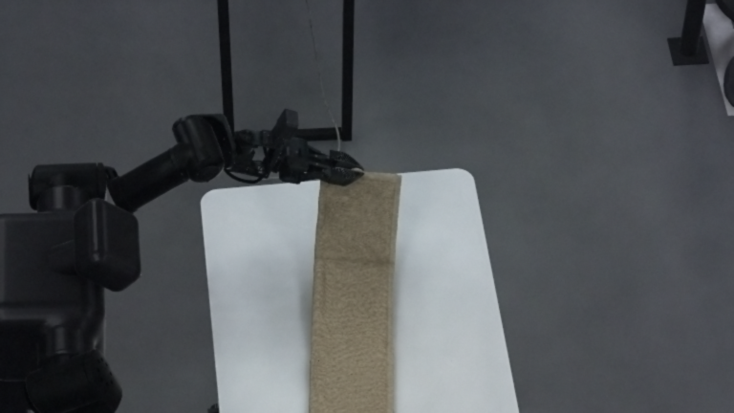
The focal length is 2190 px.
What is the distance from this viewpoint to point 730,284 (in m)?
5.569

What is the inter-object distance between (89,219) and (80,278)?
4.55 inches

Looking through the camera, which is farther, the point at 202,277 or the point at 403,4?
the point at 403,4

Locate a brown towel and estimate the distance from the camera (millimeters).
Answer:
[337,298], 4525 millimeters

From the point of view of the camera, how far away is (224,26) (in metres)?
5.457

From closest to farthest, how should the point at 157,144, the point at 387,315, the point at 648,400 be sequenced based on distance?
the point at 387,315
the point at 648,400
the point at 157,144

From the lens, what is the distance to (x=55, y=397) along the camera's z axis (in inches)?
148.18

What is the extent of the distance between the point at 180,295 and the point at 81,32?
0.954 m

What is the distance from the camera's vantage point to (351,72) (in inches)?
221.58

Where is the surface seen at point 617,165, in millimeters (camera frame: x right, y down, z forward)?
(666, -108, 5807)

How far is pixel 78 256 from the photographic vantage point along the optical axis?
12.450ft

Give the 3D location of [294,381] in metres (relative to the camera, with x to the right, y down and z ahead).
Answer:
(-0.146, 0.355, 4.428)

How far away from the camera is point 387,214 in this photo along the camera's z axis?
178.74 inches

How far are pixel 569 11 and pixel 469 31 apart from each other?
0.961 ft

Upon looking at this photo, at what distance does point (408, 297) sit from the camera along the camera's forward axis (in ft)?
14.960

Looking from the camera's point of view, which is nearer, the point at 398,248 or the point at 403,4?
the point at 398,248

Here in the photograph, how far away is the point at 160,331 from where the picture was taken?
214.53 inches

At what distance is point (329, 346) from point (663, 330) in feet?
4.277
